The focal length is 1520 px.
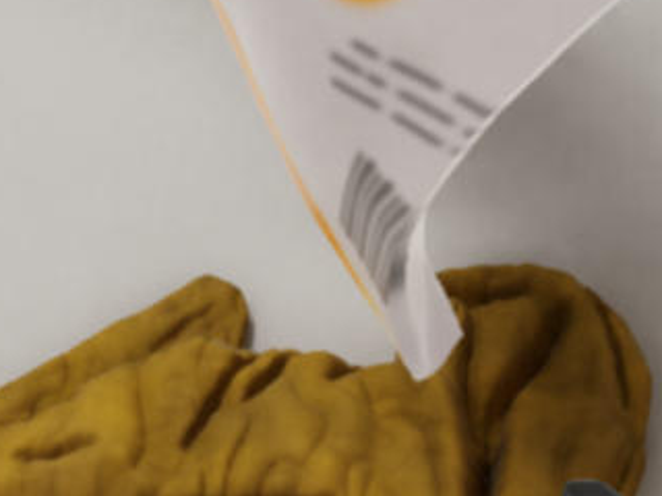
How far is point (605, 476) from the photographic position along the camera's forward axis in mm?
320

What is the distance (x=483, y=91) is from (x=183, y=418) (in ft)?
0.617

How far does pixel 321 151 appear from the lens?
17.8 centimetres

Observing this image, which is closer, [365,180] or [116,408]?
[365,180]

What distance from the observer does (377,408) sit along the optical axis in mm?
322

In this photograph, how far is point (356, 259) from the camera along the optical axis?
18.5cm

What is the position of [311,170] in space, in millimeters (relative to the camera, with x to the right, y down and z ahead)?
(-2, -9, 185)

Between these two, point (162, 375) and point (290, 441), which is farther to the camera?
point (162, 375)

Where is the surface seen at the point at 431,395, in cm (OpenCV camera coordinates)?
(2.2, 3.2, 32.7)

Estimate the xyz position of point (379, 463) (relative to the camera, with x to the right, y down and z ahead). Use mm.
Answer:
(10, 45, 313)

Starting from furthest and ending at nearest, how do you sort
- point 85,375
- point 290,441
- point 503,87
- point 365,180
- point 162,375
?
point 85,375, point 162,375, point 290,441, point 365,180, point 503,87

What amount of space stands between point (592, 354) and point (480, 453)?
0.112 ft

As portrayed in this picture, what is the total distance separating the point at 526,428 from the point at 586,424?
0.042 feet

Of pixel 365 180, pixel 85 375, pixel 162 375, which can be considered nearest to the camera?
pixel 365 180

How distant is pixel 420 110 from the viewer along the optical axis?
0.158 metres

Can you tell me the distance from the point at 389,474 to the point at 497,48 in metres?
0.177

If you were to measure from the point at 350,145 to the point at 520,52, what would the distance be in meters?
0.031

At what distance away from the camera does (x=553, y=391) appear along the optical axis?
32.9 cm

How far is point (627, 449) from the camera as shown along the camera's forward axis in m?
0.333

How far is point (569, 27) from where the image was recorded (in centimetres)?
14.1

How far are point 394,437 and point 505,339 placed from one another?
0.140ft

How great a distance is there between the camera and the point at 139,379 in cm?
33.4

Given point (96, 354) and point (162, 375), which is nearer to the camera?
point (162, 375)
